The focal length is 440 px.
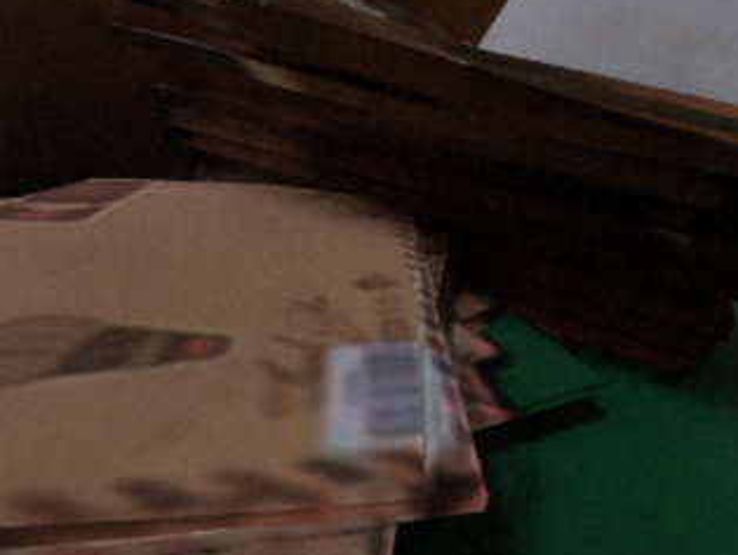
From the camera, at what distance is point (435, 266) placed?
6.17 inches

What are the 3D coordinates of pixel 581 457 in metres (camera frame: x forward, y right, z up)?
(0.102, 0.057, -0.047)

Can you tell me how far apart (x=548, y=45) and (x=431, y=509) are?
1.579 ft

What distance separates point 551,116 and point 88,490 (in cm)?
13.8

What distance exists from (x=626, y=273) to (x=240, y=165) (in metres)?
0.215

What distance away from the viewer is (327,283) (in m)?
0.122

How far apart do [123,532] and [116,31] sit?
0.861 feet

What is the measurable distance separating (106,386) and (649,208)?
144mm

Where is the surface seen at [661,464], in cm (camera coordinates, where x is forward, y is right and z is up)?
(9.8, 8.0, -5.1)

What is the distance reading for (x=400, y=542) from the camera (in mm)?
83

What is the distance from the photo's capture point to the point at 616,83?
0.085 m

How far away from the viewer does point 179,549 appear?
61mm

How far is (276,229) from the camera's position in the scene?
16.2 cm

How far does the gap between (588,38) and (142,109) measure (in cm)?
37.0

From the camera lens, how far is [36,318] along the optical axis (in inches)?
4.21

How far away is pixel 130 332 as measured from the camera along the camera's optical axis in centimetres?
10.1

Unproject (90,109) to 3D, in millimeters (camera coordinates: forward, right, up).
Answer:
(298, -130, 88)

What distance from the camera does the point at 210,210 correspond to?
7.05 inches
